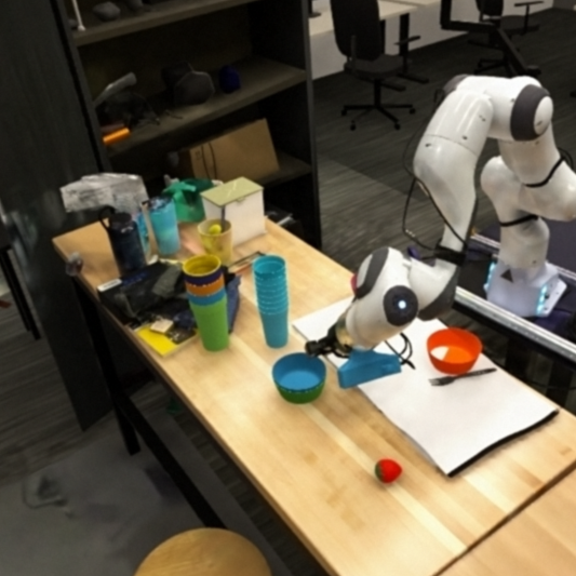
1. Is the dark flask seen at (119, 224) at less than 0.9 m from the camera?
No
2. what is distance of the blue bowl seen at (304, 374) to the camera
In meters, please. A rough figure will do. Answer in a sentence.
The depth of the blue bowl seen at (304, 374) is 1.4 m.
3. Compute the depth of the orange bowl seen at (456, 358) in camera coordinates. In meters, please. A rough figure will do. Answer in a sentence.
The orange bowl seen at (456, 358) has a depth from the camera of 1.5 m.
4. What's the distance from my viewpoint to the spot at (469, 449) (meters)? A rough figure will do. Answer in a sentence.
From the look of it, the spot at (469, 449) is 1.2 m from the camera.
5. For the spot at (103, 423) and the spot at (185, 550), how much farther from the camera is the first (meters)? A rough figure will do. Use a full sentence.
The depth of the spot at (103, 423) minus the depth of the spot at (185, 550) comes out to 1.3 m.
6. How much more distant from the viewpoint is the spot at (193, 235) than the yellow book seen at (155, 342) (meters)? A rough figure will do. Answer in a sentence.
The spot at (193, 235) sits deeper in the scene than the yellow book seen at (155, 342), by 0.4 m.
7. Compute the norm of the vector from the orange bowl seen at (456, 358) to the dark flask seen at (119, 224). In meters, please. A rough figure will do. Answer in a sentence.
In the real scene, the orange bowl seen at (456, 358) and the dark flask seen at (119, 224) are separated by 0.9 m, point to point.
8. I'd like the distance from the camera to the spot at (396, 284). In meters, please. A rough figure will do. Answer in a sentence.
The spot at (396, 284) appears at a camera distance of 1.1 m.
